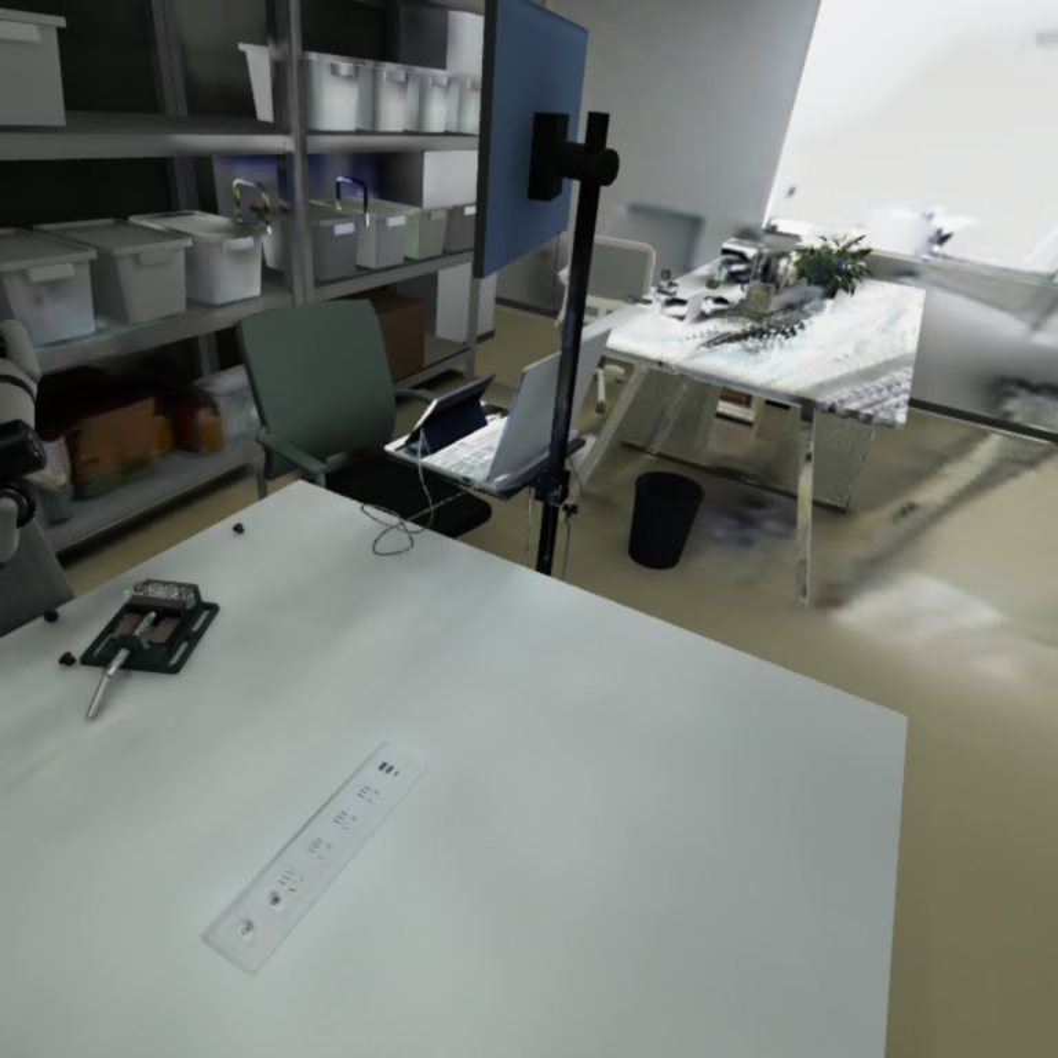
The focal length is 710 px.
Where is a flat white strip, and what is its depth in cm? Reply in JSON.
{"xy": [391, 768], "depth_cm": 88.4}
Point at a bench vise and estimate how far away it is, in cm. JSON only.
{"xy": [138, 617], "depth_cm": 102.9}
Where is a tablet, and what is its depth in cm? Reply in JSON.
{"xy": [438, 422], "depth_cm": 140.8}
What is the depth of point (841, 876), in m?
0.825
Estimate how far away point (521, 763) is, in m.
0.914
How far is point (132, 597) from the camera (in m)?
1.038
